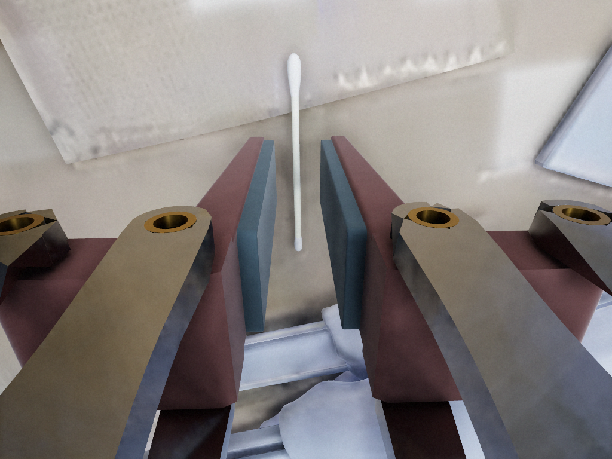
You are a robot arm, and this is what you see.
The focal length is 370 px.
Can you tell me whether point column 142, row 369 or point column 309, row 49 is closer to the camera?
[a] point column 309, row 49 [b] point column 142, row 369
Answer: b
how far is it point column 17, row 254 to point column 572, row 144
[a] 14 cm [b] 41 cm [c] 8 cm [d] 24 cm
Answer: a
What's the depth to point column 572, row 144?
[a] 8 cm [b] 18 cm [c] 12 cm [d] 5 cm
Answer: c
Give me the depth of point column 448, row 373.
[a] 2 cm [b] 3 cm [c] 5 cm [d] 9 cm
Answer: c
How much further from the camera does point column 196, row 76 appear to be than point column 129, row 384?
[a] 3 cm [b] 5 cm [c] 9 cm
Answer: c
Depth to point column 17, row 254, please.
[a] 2 cm [b] 4 cm
Answer: b
Calculate the distance from point column 448, row 373 to point column 309, row 49.
[a] 9 cm [b] 6 cm
Answer: a
